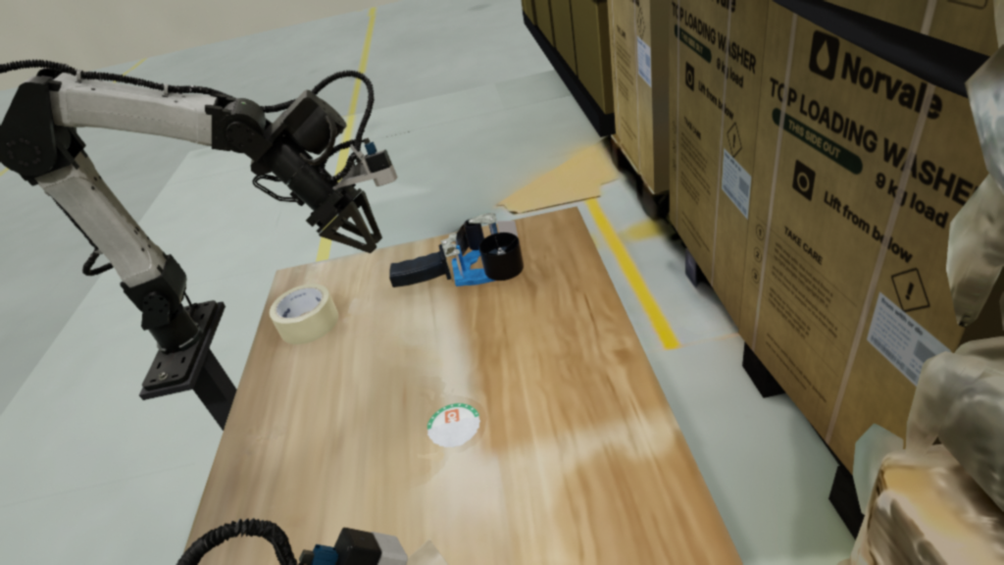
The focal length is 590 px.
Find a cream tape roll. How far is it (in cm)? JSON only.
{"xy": [310, 301], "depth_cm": 102.9}
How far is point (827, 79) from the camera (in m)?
1.040
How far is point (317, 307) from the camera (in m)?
0.962
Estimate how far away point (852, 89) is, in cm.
98.5
